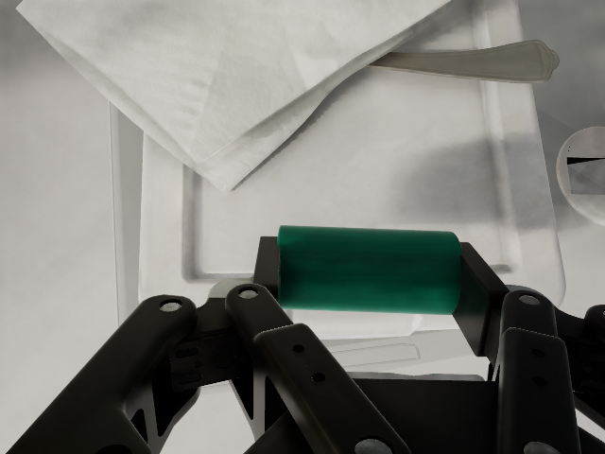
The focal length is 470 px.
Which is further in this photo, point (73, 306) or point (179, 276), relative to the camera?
point (73, 306)

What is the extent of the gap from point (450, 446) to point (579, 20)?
0.450m

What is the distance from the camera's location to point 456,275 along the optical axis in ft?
0.491

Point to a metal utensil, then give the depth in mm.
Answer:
(509, 57), 245 mm

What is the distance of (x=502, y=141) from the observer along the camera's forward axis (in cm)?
23.6

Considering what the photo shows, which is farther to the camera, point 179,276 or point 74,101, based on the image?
point 74,101

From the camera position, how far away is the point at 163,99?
0.204 m

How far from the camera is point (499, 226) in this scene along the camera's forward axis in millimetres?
232

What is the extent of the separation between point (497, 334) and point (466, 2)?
21.2 cm

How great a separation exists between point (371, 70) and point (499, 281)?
0.508 ft

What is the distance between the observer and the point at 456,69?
243 mm

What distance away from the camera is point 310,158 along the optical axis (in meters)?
0.241

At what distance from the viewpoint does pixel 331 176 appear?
0.784 feet

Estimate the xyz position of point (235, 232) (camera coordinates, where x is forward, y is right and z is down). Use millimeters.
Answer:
(233, -33, 3)

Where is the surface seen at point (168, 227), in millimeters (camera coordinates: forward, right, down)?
(226, -64, 0)

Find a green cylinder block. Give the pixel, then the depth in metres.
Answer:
(384, 257), 0.151 metres

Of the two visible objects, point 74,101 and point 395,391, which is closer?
point 395,391

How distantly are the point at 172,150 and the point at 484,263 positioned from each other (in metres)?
0.151

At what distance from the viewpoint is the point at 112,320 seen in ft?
1.058
